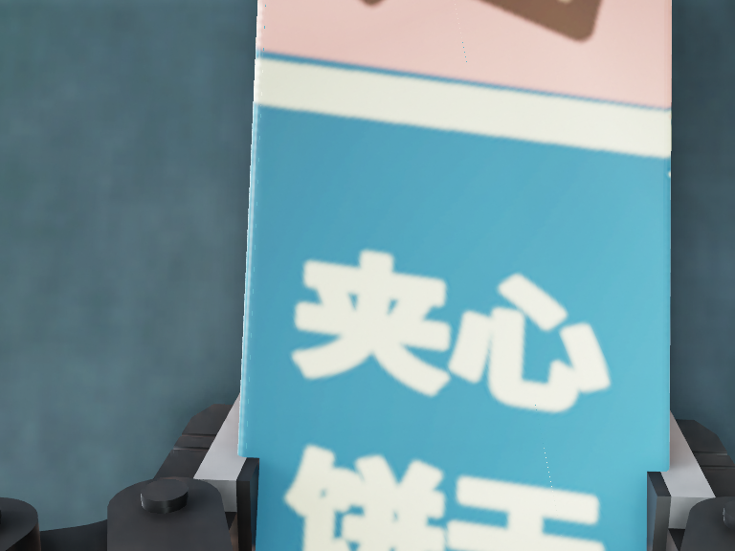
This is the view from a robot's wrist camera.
[request] How far away from the viewer does the point at (164, 55) sit?
A. 0.175 m B. 0.364 m C. 0.253 m D. 0.524 m
[reply] A
[request] Of the point at (56, 179) and the point at (304, 505), which is a longer way from the camera?
A. the point at (56, 179) B. the point at (304, 505)
[reply] A
[request] Give the depth of the point at (161, 218) relative to the camera.
A. 0.172 m B. 0.325 m C. 0.613 m D. 0.091 m
[reply] A
[request] how far away is the point at (610, 322) from the camera in this shot
A. 0.123 m B. 0.066 m
[reply] A
[request] In this picture, how far from the camera is the point at (609, 217)?
A. 0.522 m B. 0.124 m C. 0.323 m D. 0.200 m
[reply] B
